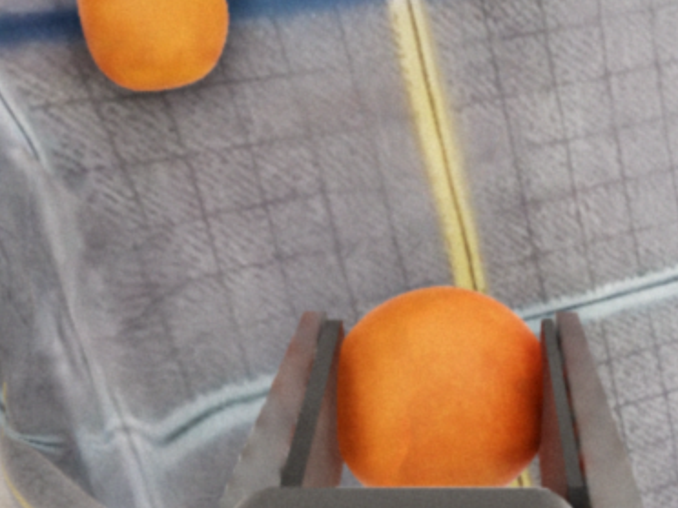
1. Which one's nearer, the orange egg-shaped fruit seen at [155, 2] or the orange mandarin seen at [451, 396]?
The orange mandarin is closer.
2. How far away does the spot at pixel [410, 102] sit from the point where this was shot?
Roughly 20.4 cm.
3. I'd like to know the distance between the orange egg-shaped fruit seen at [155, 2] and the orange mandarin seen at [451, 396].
~11.4 cm
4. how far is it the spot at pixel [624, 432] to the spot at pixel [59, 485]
Looks like 19.5 cm.
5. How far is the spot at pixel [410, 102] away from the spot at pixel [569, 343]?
About 11.4 cm apart.
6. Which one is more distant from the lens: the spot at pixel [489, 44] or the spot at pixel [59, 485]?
the spot at pixel [59, 485]
